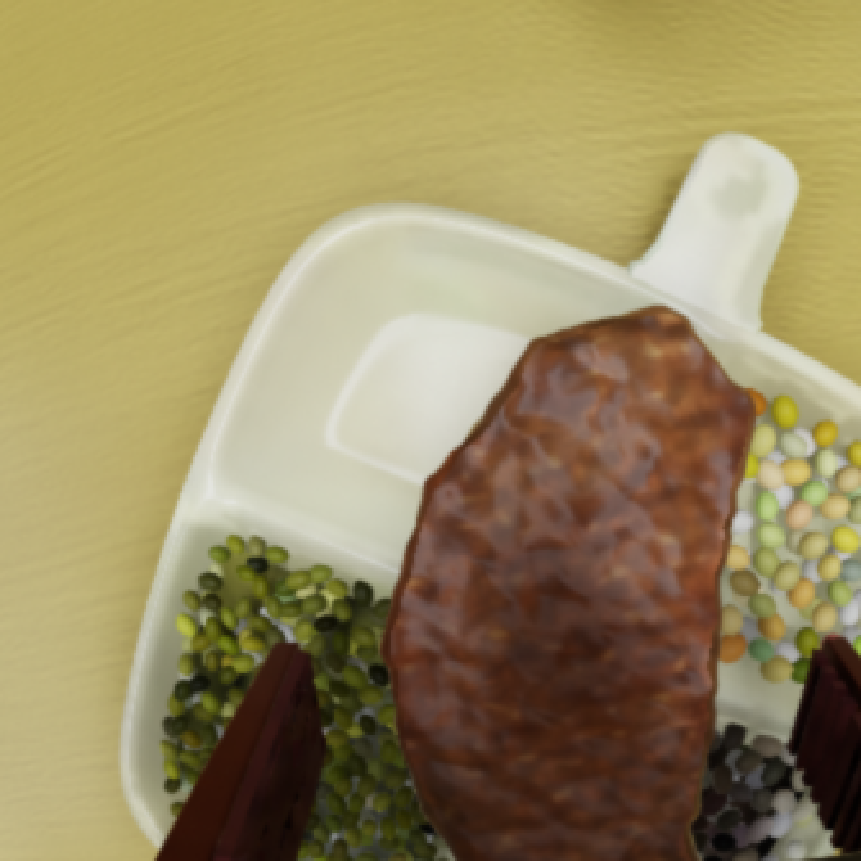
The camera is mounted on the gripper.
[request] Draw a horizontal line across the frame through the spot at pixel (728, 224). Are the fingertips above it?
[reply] no
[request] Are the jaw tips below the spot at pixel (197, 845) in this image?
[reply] no
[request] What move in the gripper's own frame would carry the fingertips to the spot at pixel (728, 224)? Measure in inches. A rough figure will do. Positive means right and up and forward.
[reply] (1, 3, 2)
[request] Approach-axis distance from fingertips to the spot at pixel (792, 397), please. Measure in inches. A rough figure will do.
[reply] 2
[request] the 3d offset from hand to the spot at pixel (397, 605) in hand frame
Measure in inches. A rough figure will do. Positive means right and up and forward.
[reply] (-1, 0, 1)
